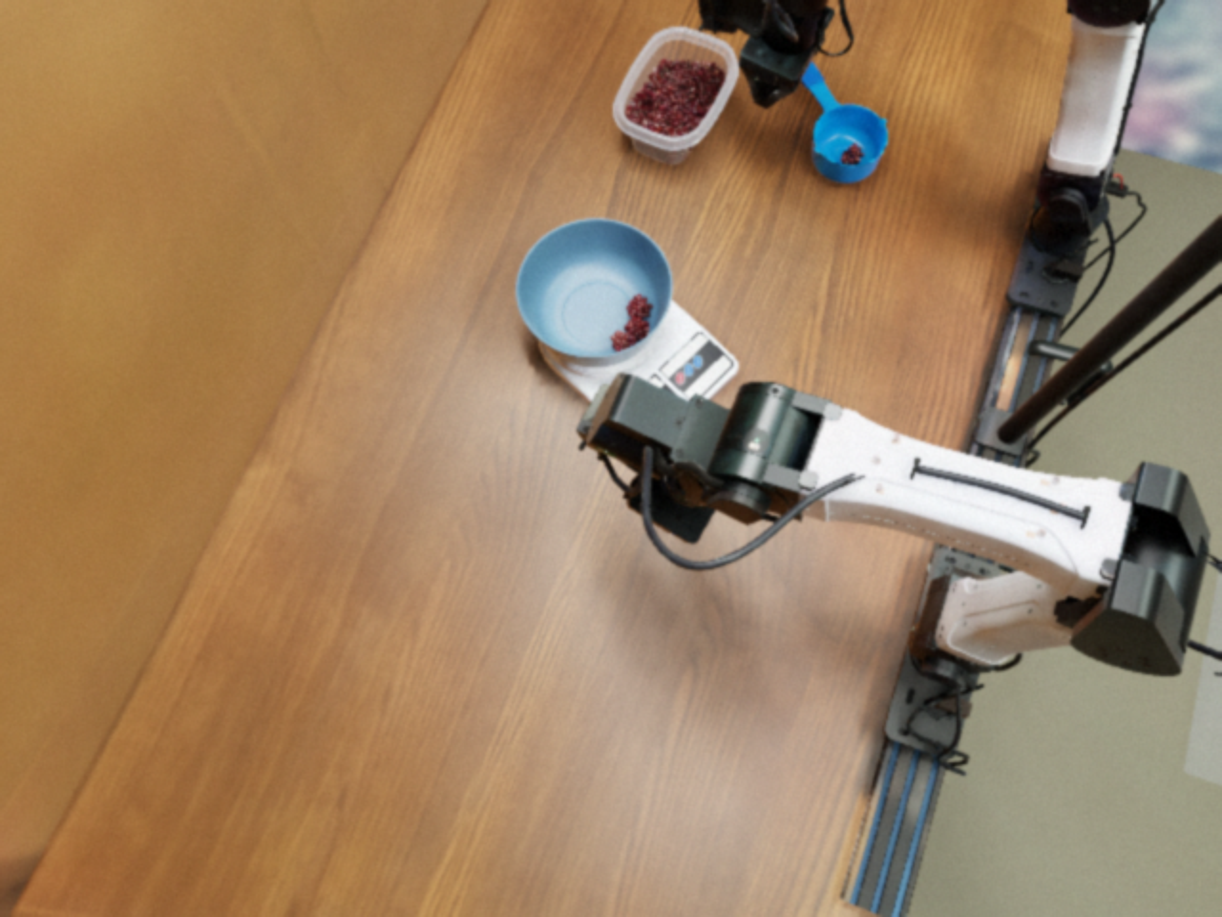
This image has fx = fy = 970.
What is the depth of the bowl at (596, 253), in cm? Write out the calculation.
Real size ≈ 16.4 cm
Edge pixels: (542, 343), (648, 237)
Size in pixels = √((648 - 542)² + (343 - 237)²) = 150 px
Distance = focal length · real size / size in pixels = 970 · 16.4 / 150 = 106.1 cm
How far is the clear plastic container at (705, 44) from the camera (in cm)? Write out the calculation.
Real size ≈ 15.8 cm
Edge pixels: (639, 150), (709, 34)
Size in pixels = √((709 - 639)² + (150 - 34)²) = 135 px
Distance = focal length · real size / size in pixels = 970 · 15.8 / 135 = 113.5 cm
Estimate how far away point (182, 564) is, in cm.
104.4
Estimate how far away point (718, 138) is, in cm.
120.9
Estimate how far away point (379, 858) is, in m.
0.960
